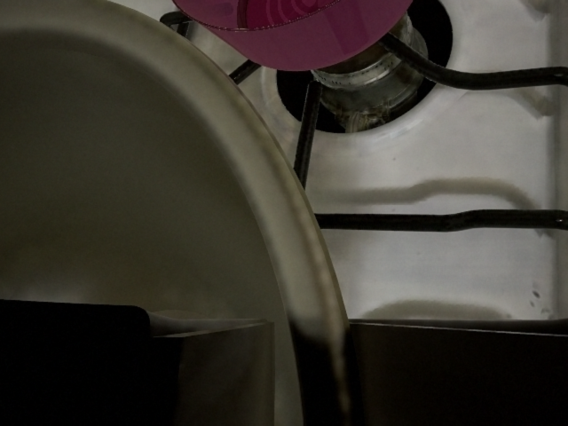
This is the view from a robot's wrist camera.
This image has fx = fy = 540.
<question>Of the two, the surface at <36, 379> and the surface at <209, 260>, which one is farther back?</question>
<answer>the surface at <209, 260></answer>
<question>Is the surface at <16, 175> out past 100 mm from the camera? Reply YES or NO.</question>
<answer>YES</answer>
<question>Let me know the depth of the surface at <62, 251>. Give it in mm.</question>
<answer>177 mm</answer>
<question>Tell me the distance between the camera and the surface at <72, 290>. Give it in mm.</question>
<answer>182 mm</answer>
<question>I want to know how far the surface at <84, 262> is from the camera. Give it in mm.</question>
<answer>179 mm</answer>
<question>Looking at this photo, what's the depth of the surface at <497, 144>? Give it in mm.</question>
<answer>254 mm</answer>
